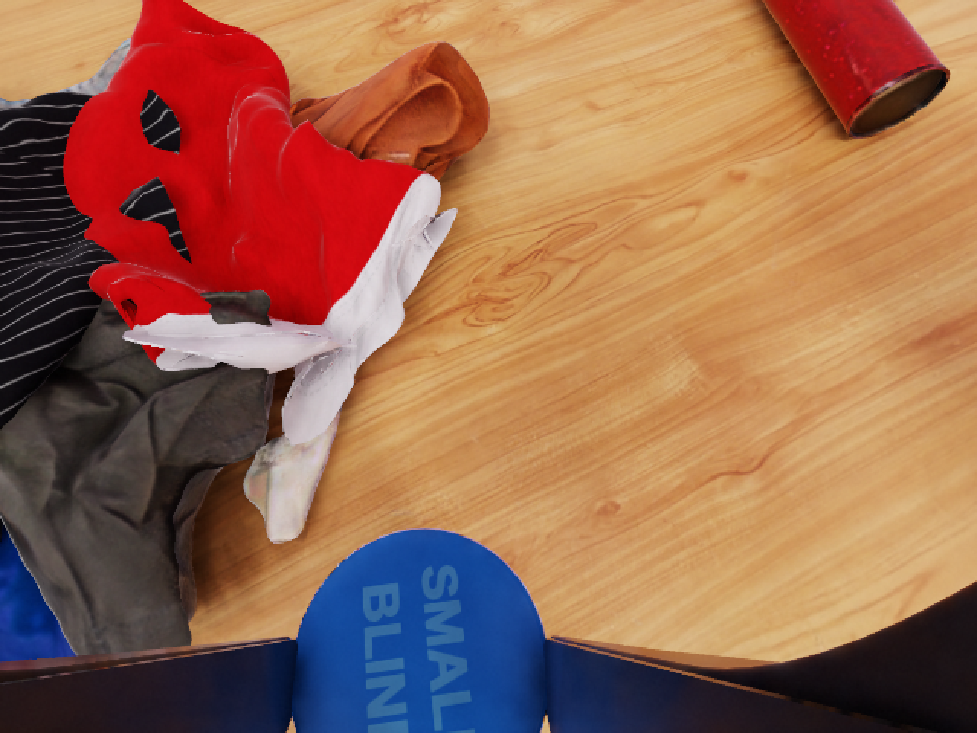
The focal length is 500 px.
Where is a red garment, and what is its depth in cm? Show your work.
Position in the image: (223, 83)
Edge pixels: (73, 122), (404, 317)
Apparent size = √((404 − 73)² + (317 − 122)²) = 384 px
Physical size ≈ 16.5 cm
Distance = focal length × physical size / apparent size = 500 × 16.5 / 384 = 21.5 cm
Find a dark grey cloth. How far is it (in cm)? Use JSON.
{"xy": [142, 442], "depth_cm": 15.2}
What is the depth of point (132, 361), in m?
0.165
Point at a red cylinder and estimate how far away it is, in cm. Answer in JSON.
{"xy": [855, 66], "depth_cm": 23.8}
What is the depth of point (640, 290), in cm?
22.9
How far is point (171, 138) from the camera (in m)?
0.217
